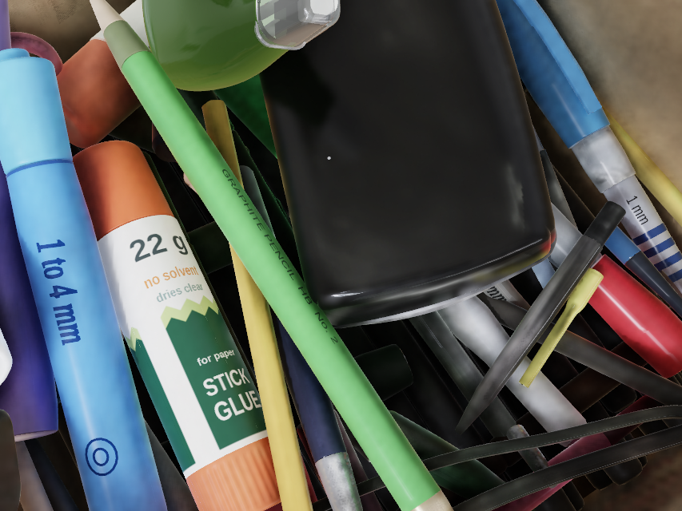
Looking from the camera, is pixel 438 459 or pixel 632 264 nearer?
pixel 438 459

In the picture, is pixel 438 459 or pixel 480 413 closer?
pixel 438 459

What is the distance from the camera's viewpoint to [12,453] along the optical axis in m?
0.078

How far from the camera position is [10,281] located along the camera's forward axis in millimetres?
184

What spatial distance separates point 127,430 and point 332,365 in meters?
0.049

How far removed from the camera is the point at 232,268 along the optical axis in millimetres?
242

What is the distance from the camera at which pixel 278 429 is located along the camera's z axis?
7.01 inches

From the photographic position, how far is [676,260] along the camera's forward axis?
21.9cm

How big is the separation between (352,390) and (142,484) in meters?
0.052

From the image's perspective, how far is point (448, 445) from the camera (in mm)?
194

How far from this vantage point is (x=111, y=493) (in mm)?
178

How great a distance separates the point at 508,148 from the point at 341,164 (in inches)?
1.50

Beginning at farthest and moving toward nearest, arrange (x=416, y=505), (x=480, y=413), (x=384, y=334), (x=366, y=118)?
1. (x=384, y=334)
2. (x=480, y=413)
3. (x=366, y=118)
4. (x=416, y=505)

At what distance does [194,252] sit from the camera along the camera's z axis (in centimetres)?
21.4

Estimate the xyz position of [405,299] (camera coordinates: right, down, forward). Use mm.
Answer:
(14, 10, 183)

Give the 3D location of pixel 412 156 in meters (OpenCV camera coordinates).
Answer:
(0.016, -0.022, 0.185)

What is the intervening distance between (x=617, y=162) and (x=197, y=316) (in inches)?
4.67
